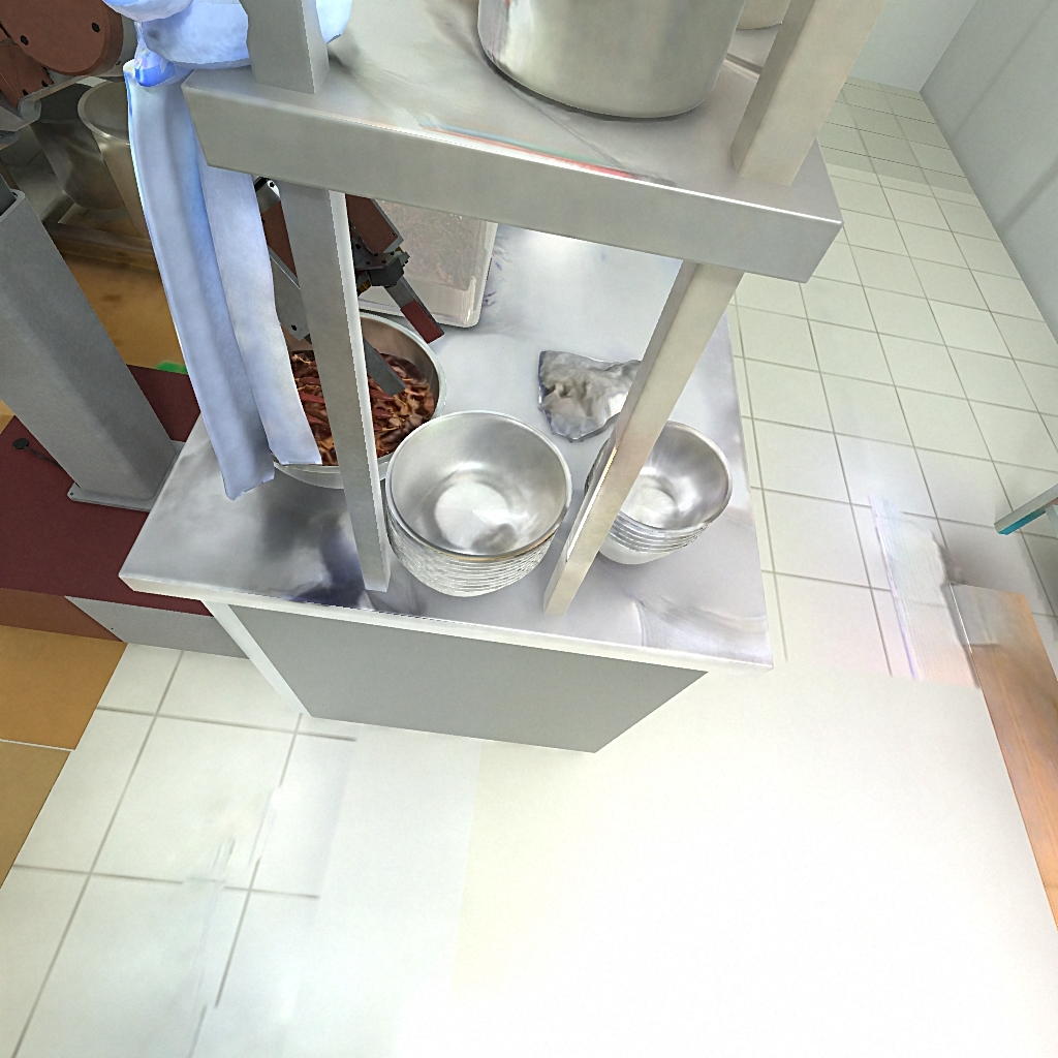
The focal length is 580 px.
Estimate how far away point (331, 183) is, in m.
0.24
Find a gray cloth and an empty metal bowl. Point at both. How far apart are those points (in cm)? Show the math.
Gray cloth: pixel (600, 384), depth ≈ 77.9 cm
Empty metal bowl: pixel (480, 503), depth ≈ 59.0 cm
Offset in the image plane ≈ 22.1 cm
Depth offset = 77.9 - 59.0 = 18.9 cm
Distance = sqrt(offset in the image plane^2 + depth offset^2) = sqrt(22.1^2 + 18.9^2) = 29.1 cm
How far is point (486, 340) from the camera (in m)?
0.84
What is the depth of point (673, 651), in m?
0.64
